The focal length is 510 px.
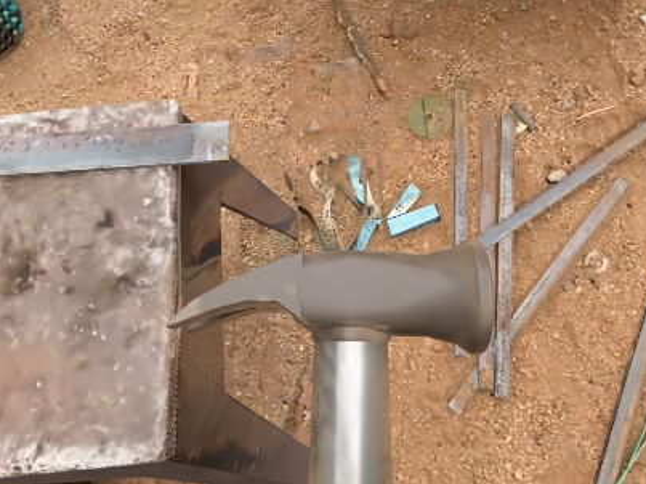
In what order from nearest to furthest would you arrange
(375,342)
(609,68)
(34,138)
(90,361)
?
(375,342)
(90,361)
(34,138)
(609,68)

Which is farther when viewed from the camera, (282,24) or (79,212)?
(282,24)

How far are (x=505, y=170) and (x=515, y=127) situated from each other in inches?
2.76

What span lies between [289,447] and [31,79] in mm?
666

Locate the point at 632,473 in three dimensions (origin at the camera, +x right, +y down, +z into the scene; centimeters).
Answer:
(34.7, 25.8, 57.8)

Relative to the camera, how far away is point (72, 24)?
0.774m

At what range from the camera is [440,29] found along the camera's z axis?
74.2 centimetres

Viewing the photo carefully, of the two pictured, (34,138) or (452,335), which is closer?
(452,335)

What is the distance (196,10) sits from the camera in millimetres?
769

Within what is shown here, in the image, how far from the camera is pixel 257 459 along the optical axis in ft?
1.052

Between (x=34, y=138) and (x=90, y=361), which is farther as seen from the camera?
(x=34, y=138)

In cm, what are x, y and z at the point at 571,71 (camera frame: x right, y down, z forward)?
(35.5, -24.5, 70.8)

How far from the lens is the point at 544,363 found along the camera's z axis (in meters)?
0.615

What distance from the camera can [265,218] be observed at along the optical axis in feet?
1.454

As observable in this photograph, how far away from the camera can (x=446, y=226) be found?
0.666m

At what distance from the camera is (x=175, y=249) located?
0.714 feet

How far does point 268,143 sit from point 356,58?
18.5cm

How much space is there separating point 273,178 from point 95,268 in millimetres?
491

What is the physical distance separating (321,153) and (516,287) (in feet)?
1.025

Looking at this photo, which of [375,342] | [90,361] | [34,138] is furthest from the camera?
[34,138]

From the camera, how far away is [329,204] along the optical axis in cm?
68.3

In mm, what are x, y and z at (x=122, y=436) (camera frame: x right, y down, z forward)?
(-74, 71, 192)

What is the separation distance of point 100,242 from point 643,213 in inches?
26.15
